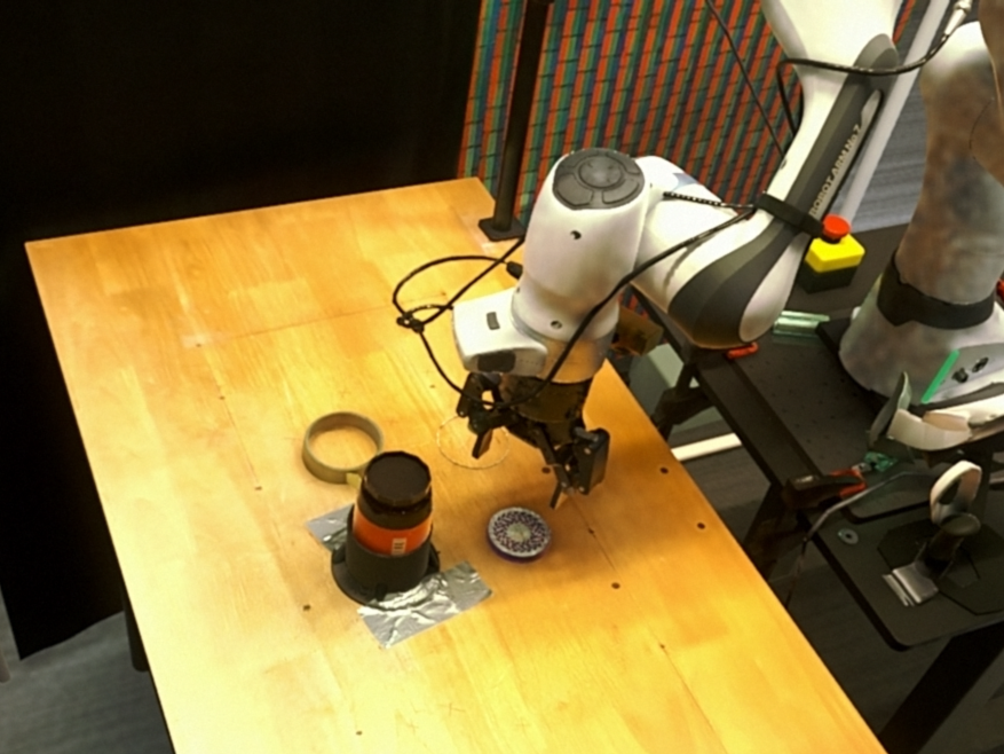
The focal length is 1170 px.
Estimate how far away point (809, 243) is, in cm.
91.0
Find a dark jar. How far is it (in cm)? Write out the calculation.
Pixel: (401, 492)
Opposite edges: (388, 554), (401, 450)
Size in the image = √((401 - 388)² + (554 - 450)²) = 105 px
Physical size ≈ 9.5 cm
Depth = focal length × physical size / size in the image = 1170 × 9.5 / 105 = 105.9 cm
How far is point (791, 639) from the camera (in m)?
1.14
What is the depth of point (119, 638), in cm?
202.5
